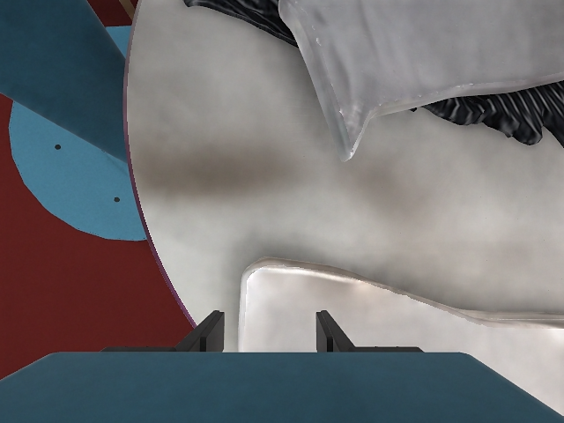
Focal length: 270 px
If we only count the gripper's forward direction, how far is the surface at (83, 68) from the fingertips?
16.4 cm

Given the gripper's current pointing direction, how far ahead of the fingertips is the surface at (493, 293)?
14.8 cm

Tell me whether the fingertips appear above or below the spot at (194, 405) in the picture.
above

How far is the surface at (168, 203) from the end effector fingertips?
16.0 cm

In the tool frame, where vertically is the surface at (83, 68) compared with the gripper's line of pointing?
27.1 cm up

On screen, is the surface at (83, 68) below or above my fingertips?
above

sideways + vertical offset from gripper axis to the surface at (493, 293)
25.3 cm right, 1.2 cm down

